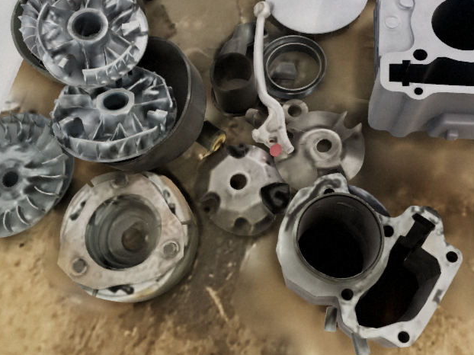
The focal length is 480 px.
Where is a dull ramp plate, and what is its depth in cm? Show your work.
Pixel: (258, 203)
Edges: (216, 149), (267, 228)
Apparent size = √((267 − 216)² + (228 − 149)²) = 94 px
Physical size ≈ 9.2 cm
Depth = focal length × physical size / apparent size = 480 × 9.2 / 94 = 47.0 cm
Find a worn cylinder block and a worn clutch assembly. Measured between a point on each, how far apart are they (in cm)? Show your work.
Worn cylinder block: at (322, 231), depth ≈ 42.6 cm
Worn clutch assembly: at (100, 250), depth ≈ 43.6 cm
Offset across the image ≈ 20.2 cm
Depth offset = 43.6 − 42.6 = 1.0 cm
Total distance = √(offset across the image² + depth offset²) = √(20.2² + 1.0²) = 20.2 cm
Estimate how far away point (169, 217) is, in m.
0.416
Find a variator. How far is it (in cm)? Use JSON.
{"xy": [110, 9], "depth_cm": 45.9}
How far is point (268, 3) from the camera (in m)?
0.491
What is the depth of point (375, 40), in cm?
41.9
